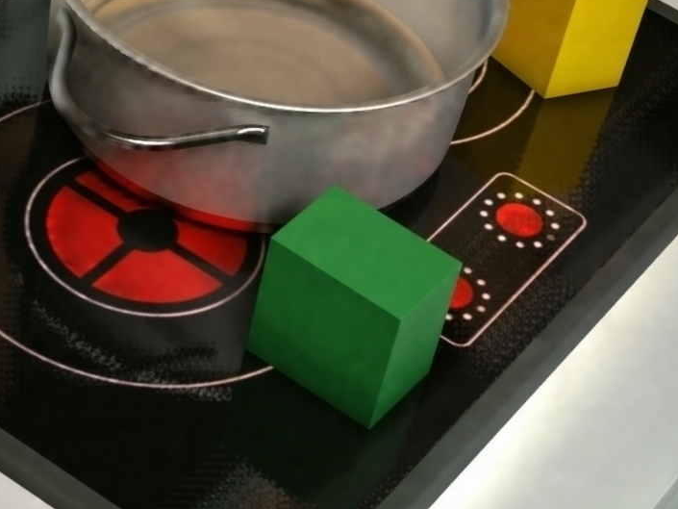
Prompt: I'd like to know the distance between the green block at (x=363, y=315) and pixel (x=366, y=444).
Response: About 3.5 cm

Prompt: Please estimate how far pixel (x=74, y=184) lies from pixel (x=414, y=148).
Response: About 8.8 cm

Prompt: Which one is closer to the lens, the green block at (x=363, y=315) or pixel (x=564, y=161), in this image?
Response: The green block at (x=363, y=315)

